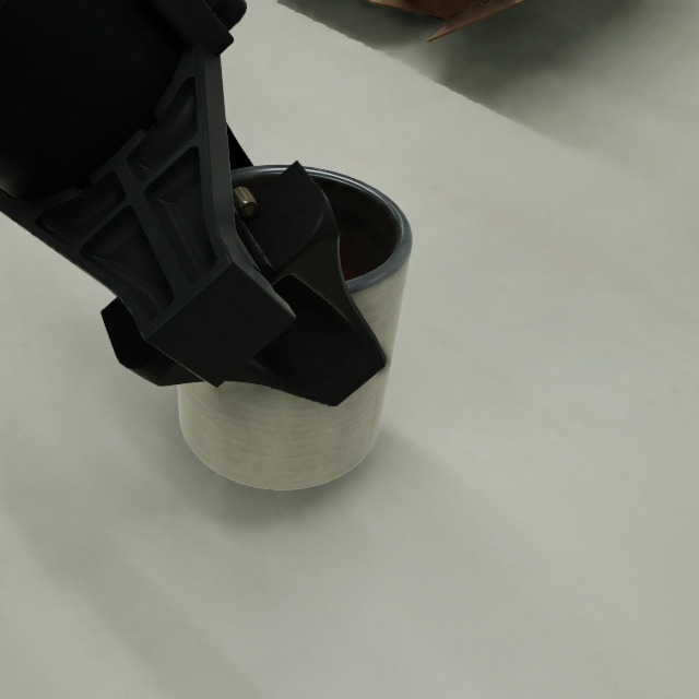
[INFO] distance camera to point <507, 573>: 27.3 centimeters
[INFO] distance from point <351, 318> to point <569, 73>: 33.7 centimeters
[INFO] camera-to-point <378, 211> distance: 24.7 centimeters
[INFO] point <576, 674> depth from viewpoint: 25.1 centimeters
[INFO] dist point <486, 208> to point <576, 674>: 22.3 centimeters
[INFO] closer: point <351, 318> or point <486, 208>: point <351, 318>
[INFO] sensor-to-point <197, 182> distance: 15.3 centimeters
